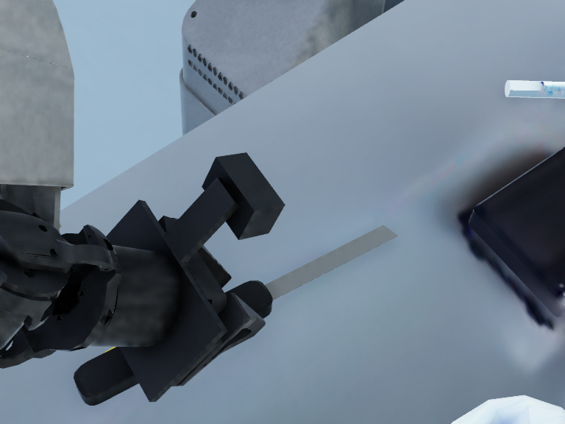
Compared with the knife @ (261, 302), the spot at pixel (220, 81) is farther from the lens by 705 millimetres.
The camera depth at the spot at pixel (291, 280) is 612 millimetres.
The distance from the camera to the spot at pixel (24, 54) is 413 millimetres.
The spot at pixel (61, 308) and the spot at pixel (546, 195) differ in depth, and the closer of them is the spot at pixel (61, 308).
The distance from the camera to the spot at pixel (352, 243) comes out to 633 millimetres.
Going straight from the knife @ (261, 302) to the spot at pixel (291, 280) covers 32 millimetres.
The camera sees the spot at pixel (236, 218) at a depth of 481 millimetres.
